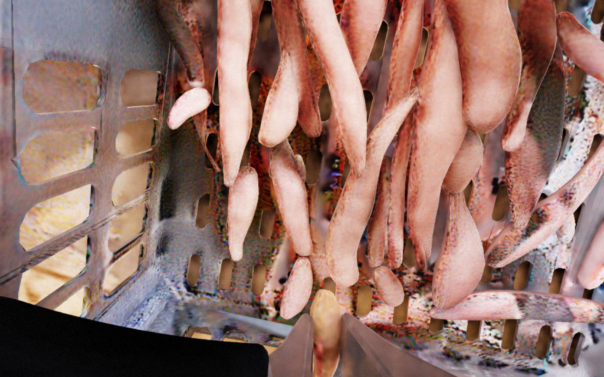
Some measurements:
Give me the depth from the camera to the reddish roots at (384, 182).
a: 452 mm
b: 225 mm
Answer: b: 225 mm
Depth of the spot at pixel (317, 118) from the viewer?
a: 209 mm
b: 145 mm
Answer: a: 209 mm
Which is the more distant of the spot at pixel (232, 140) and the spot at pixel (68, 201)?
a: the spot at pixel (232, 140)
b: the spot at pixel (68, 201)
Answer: b: the spot at pixel (68, 201)
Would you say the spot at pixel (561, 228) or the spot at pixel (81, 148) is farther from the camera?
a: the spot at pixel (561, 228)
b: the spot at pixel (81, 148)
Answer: b: the spot at pixel (81, 148)
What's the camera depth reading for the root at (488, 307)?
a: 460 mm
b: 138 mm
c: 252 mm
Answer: c: 252 mm
